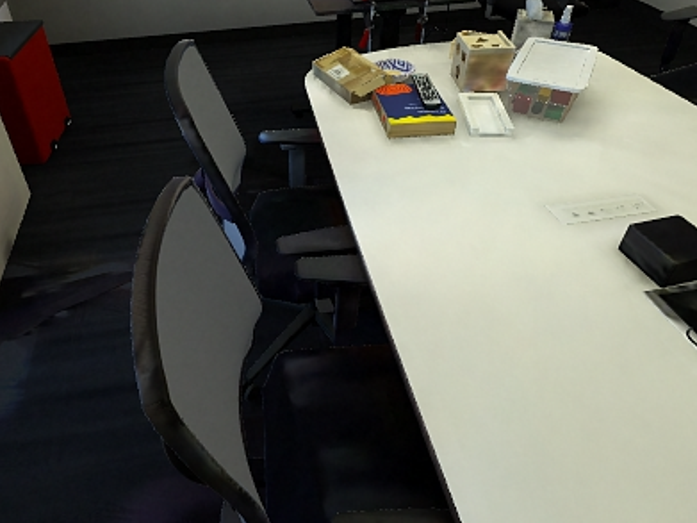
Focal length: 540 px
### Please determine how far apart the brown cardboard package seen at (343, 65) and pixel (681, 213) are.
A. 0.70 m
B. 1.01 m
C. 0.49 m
B. 1.01 m

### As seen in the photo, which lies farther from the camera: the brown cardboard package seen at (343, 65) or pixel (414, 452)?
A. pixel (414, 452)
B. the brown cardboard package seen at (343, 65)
B. the brown cardboard package seen at (343, 65)

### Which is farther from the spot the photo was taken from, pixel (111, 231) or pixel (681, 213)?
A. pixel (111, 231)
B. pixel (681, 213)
A. pixel (111, 231)

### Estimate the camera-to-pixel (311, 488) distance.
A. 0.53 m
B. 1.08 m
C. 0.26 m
B. 1.08 m

